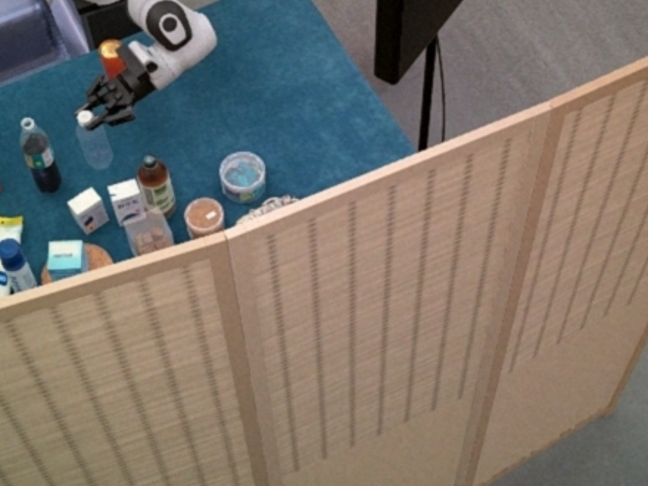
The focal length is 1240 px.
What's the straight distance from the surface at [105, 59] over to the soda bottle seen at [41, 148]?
0.9 feet

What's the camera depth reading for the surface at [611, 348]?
9.2 feet

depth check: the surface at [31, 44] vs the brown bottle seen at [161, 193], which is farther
the surface at [31, 44]

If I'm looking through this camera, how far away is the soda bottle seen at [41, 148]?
8.7 feet

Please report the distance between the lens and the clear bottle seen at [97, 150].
9.0 feet

